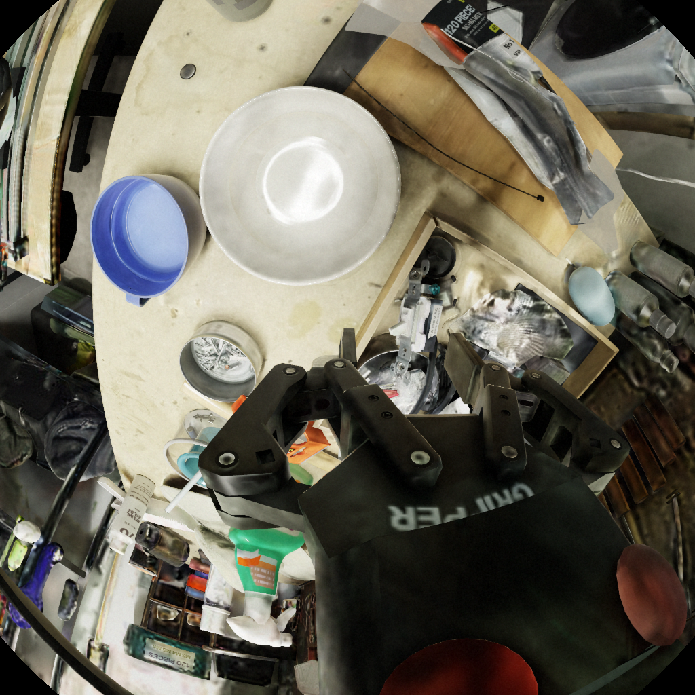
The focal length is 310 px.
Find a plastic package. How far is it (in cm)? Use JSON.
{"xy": [508, 99], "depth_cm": 15.2}
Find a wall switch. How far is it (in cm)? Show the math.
Location: (425, 322)
Edge pixels: (402, 382), (427, 260)
Span in the image = √((427 - 402)² + (382 - 260)²) = 125 px
Real span ≈ 10.5 cm
Distance = focal length × real span / span in the image = 310 × 10.5 / 125 = 26.0 cm
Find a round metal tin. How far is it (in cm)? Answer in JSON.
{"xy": [204, 381], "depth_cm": 32.8}
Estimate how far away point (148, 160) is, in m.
0.206
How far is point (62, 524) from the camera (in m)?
0.770
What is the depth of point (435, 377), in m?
0.307
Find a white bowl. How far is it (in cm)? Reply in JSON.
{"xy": [315, 203], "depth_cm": 23.6}
